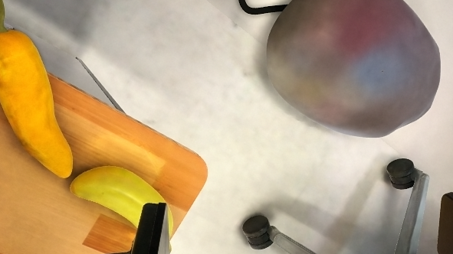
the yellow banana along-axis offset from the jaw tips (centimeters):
18
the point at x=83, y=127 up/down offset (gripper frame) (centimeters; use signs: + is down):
3
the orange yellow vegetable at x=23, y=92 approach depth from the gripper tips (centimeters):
16
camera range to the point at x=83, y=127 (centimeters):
37
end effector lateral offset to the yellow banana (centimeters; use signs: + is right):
-9
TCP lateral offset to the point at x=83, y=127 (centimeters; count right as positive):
-12
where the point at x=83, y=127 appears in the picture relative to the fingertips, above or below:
above
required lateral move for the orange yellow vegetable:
left
